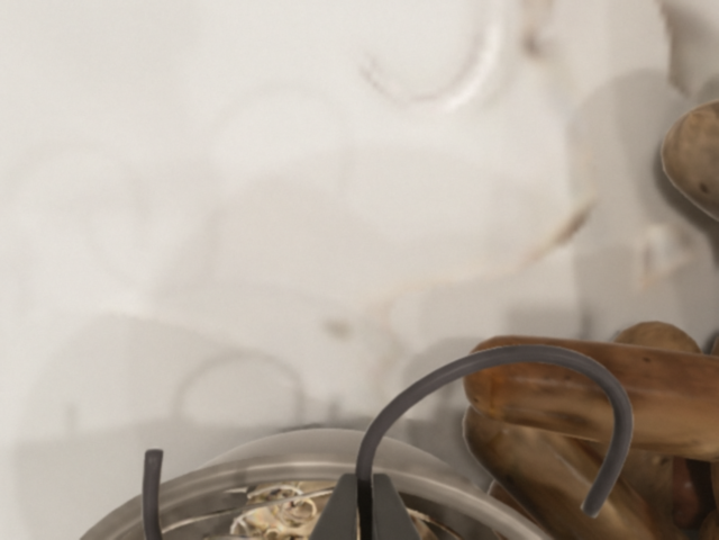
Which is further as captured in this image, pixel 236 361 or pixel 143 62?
pixel 236 361

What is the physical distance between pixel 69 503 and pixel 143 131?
0.166 m

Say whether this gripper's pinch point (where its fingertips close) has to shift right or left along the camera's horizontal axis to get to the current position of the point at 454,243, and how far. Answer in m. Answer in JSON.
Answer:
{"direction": "right", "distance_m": 0.034}

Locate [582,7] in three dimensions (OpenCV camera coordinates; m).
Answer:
(0.074, -0.087, 0.166)

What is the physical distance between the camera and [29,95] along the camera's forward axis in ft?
0.574

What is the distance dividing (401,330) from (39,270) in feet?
0.463

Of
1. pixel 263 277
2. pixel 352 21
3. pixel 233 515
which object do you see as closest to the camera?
pixel 352 21

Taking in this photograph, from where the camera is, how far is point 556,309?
0.636 ft

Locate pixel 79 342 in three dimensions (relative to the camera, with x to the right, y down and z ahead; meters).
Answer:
(-0.112, 0.029, 0.200)

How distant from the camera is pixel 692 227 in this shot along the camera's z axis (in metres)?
0.185

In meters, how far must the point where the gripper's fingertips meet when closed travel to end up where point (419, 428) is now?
0.108

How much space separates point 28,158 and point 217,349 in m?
0.097

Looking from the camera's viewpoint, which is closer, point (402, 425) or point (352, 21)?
point (352, 21)

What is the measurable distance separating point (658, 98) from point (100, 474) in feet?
0.867

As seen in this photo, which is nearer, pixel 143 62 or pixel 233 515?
pixel 143 62

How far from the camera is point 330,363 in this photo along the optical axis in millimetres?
201

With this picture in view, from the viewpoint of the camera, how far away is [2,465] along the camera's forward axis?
0.216 metres

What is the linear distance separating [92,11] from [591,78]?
17.0 cm

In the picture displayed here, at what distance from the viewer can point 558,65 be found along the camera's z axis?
171mm

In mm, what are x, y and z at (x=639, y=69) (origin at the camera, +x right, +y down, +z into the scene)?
(95, -68, 171)

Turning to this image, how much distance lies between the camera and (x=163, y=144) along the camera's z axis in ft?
0.587

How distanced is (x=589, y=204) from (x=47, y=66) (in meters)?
0.197

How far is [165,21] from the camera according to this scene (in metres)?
0.168

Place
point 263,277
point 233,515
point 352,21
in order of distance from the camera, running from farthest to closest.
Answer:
point 233,515, point 263,277, point 352,21

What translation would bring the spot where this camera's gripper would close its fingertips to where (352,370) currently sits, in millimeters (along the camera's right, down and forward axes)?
(-4, -7, 97)

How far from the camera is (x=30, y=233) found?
0.188m

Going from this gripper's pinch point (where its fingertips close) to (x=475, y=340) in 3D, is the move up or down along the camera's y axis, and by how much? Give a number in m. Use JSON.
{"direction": "up", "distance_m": 0.019}
